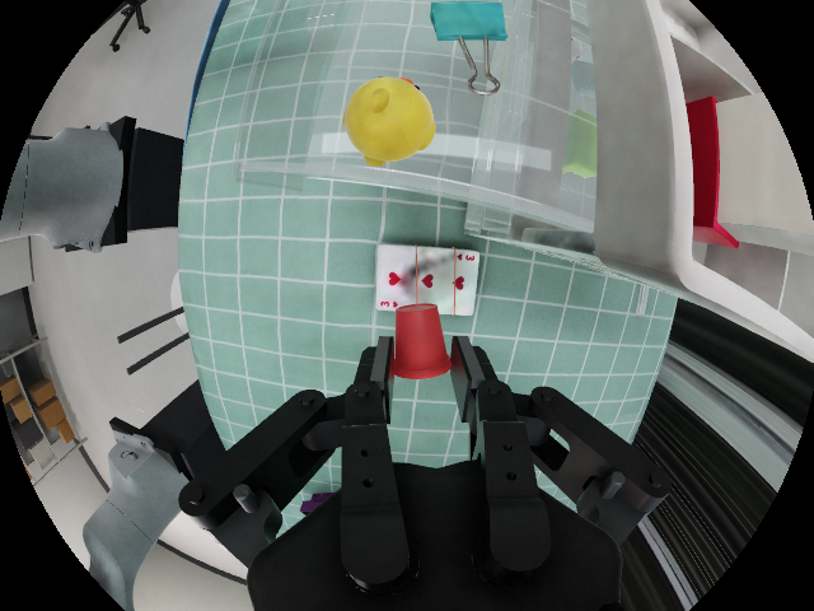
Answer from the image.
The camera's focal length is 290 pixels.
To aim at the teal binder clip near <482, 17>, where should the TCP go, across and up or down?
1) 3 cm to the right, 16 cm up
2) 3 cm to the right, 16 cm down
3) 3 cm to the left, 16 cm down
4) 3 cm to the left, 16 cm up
1
